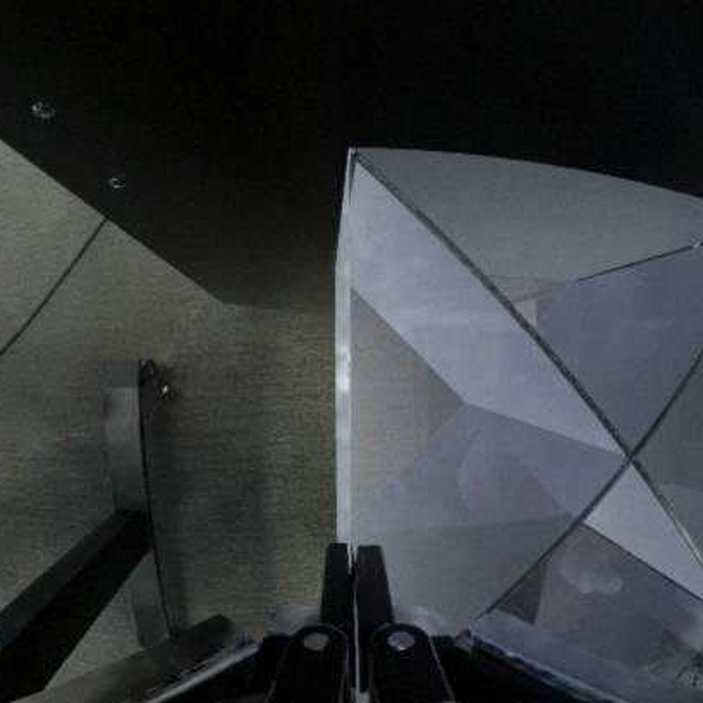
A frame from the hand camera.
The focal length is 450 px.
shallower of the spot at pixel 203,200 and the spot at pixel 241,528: The spot at pixel 203,200
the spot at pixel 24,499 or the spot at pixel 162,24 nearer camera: The spot at pixel 162,24
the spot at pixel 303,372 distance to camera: 81.4 cm
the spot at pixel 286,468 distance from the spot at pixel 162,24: 78.5 cm
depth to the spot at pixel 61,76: 9.9 cm
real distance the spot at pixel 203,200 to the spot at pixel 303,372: 60.8 cm
